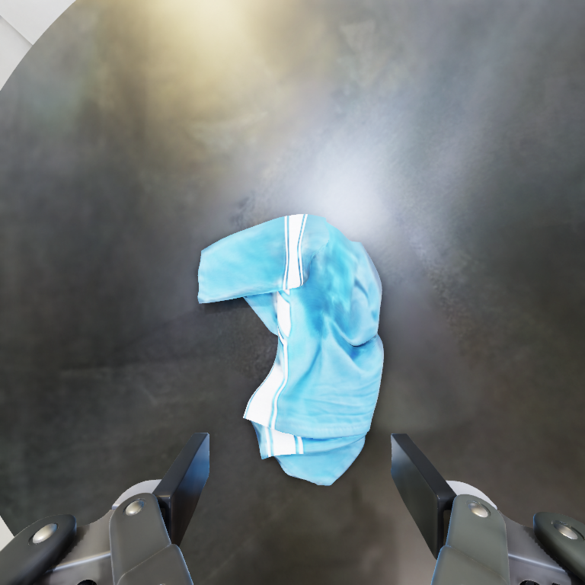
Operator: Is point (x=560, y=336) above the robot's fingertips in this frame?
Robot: yes
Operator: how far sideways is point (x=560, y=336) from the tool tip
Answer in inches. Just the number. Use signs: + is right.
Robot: 11.2
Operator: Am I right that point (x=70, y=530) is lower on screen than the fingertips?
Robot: yes
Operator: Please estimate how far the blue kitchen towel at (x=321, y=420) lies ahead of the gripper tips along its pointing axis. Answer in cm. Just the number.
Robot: 12.6
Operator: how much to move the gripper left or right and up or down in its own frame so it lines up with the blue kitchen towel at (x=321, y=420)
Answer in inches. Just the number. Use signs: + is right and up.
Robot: [1.1, -2.3]
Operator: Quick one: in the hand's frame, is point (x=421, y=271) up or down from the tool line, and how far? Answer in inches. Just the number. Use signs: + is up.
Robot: 4.1
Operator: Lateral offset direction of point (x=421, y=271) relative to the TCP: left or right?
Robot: right
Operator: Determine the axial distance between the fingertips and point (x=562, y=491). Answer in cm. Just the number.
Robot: 11.6
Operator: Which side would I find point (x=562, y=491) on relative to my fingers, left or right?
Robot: right
